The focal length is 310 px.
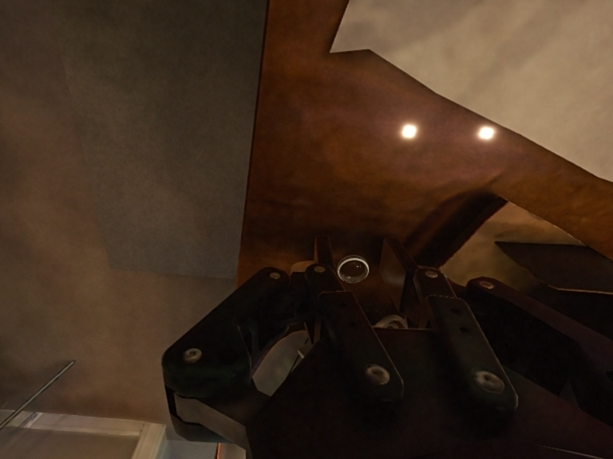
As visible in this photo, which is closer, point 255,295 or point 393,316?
point 255,295

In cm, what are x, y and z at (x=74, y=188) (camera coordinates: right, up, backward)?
(-77.4, 13.7, -95.9)

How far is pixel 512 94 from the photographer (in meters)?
0.141

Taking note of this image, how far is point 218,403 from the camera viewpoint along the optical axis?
7.7 cm

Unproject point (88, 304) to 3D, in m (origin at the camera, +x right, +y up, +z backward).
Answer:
(-0.901, -0.308, -1.190)

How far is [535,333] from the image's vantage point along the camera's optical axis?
0.349 ft

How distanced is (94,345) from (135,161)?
929mm

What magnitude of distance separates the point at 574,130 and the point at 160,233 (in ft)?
3.599

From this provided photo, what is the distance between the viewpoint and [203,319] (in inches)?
3.66

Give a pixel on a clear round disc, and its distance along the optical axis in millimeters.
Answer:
(351, 271), 176 millimeters

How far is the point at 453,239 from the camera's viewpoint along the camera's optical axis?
0.581ft

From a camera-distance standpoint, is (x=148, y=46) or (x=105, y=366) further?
(x=105, y=366)

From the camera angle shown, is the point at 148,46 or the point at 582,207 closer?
the point at 582,207

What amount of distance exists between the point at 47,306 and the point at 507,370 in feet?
5.268

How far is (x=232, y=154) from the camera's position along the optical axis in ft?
3.039

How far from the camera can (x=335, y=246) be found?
0.583 feet

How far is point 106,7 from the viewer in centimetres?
73.5
